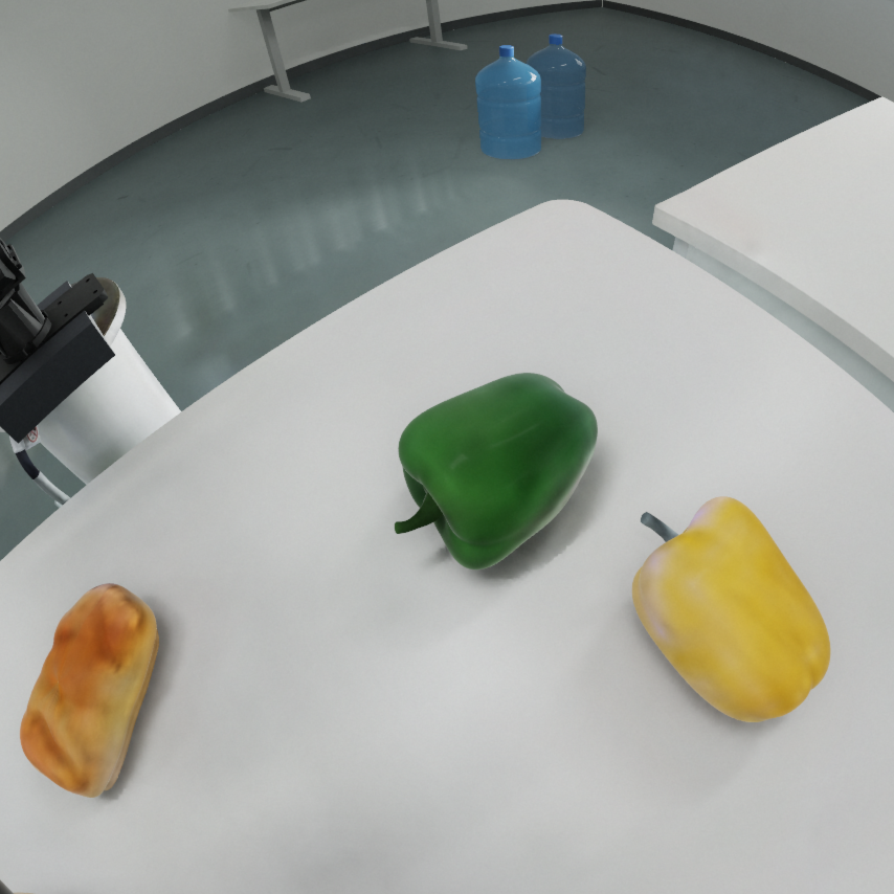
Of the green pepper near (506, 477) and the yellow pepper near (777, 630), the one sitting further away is the green pepper.
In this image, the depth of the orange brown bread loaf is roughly 194mm.
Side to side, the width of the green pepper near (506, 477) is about 75mm.
